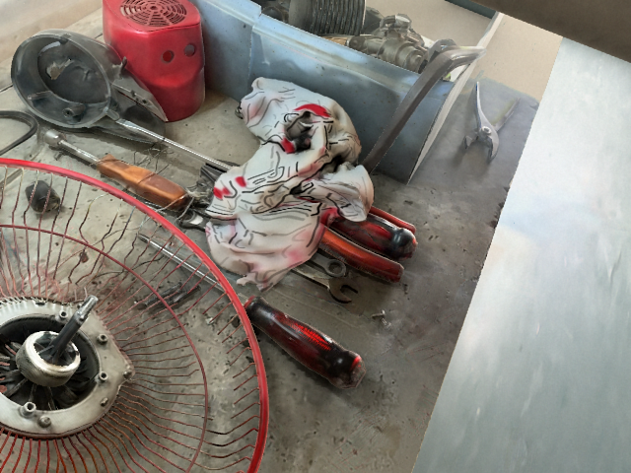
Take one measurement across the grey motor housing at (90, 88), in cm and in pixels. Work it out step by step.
Physical span ≈ 8.4 cm
Opposite edges: (83, 127), (100, 41)
Apparent span = sqrt((100 - 83)^2 + (127 - 41)^2) = 88 px
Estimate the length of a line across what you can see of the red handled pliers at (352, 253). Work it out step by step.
Physical span ≈ 7.9 cm
Opposite edges: (322, 238), (401, 277)
Apparent span = sqrt((401 - 322)^2 + (277 - 238)^2) = 88 px
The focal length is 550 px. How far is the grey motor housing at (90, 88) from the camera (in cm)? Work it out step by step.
Distance from the camera = focal length * physical span / apparent span = 550 * 8.4 / 88 = 52.5 cm
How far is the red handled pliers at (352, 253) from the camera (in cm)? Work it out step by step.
Distance from the camera = focal length * physical span / apparent span = 550 * 7.9 / 88 = 49.4 cm
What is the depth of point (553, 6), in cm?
18.6
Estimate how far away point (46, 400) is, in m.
0.35
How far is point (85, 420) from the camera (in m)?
0.34
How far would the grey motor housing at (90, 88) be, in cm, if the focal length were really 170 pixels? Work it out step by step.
Distance from the camera = focal length * physical span / apparent span = 170 * 8.4 / 88 = 16.2 cm
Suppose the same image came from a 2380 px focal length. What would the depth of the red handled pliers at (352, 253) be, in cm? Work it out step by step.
Distance from the camera = focal length * physical span / apparent span = 2380 * 7.9 / 88 = 213.7 cm
